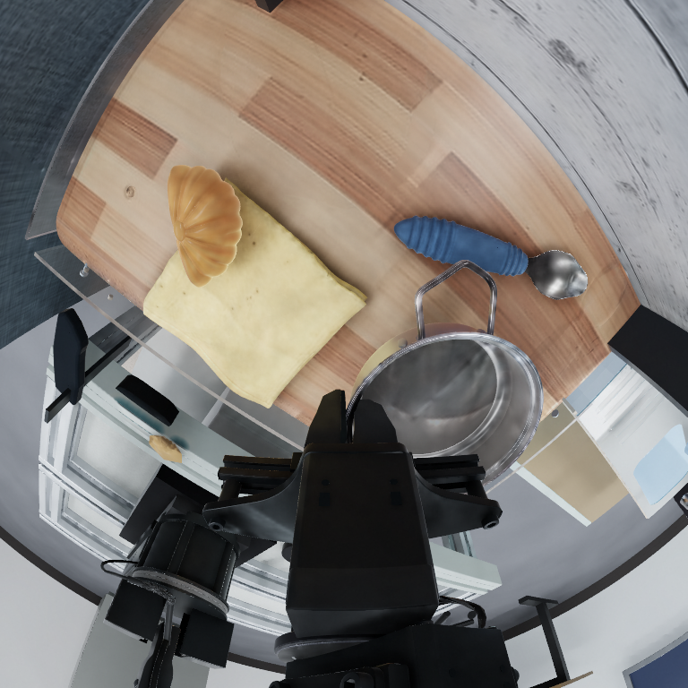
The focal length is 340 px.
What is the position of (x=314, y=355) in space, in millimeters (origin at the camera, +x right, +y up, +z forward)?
(-18, -7, 216)

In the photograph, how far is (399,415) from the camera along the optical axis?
0.174m

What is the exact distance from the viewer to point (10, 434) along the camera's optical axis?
0.989 m

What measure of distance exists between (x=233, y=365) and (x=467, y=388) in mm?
140

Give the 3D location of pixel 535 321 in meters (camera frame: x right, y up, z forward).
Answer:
(0.128, 0.015, 0.204)

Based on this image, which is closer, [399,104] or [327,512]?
[327,512]

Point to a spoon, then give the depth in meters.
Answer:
[467,244], 0.168 meters

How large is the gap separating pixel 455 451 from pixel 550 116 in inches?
7.62

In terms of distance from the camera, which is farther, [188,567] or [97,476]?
[97,476]

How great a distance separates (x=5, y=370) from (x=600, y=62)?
159.2cm

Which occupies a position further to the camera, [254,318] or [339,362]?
[339,362]

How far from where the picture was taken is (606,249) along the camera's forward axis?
180 millimetres

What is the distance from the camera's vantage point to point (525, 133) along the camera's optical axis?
0.502 feet

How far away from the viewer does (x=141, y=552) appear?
25.8 centimetres

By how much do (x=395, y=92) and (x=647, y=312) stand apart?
23.5 centimetres

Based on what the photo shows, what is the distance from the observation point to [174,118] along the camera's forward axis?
0.150 m

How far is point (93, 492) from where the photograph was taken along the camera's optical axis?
1.061 ft

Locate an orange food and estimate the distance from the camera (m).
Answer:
[215, 229], 0.136 m

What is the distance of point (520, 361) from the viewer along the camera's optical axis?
137 mm
